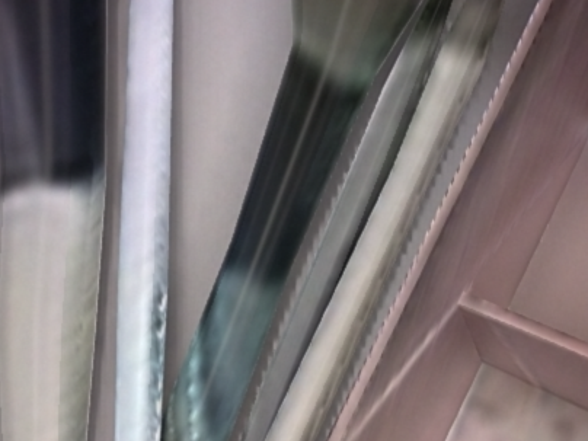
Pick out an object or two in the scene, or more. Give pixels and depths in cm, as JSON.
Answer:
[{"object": "long whitish rod", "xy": [143, 371], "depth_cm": 23.2}]

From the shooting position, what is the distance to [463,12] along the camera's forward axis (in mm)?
249

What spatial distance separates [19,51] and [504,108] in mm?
73

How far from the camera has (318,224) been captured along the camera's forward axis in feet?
0.825

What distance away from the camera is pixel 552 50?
25.0cm

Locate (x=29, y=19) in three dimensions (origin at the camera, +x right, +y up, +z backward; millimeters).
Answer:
(-40, 30, -247)

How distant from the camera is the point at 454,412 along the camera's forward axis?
326 mm

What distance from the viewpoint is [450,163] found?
250 mm

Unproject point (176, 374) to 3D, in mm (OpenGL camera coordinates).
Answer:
(-18, -24, -250)

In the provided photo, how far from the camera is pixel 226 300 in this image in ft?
0.775

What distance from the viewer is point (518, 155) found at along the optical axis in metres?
0.262

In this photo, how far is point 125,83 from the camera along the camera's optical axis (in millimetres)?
262
